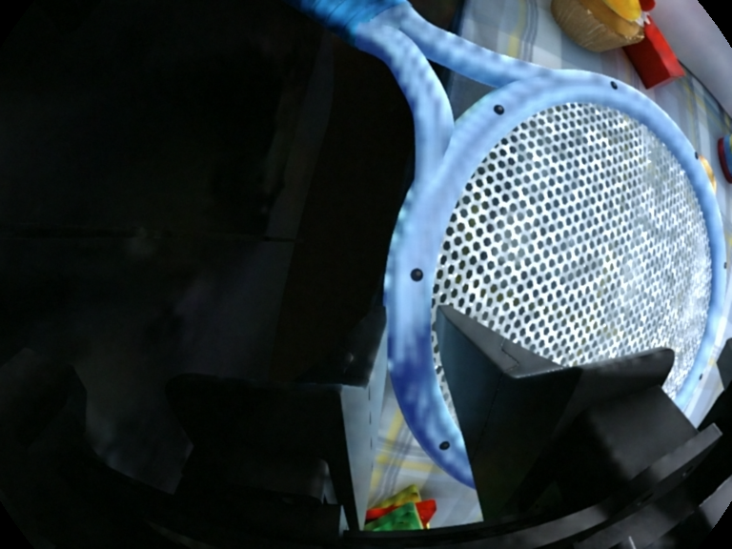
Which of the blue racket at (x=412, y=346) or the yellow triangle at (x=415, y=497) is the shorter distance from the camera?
the blue racket
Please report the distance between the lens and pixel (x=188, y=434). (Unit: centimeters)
4.0cm
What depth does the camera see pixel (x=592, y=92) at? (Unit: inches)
3.5in
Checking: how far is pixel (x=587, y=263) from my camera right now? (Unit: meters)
0.103m
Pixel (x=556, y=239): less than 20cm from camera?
yep
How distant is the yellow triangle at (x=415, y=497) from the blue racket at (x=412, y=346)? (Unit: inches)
4.6in
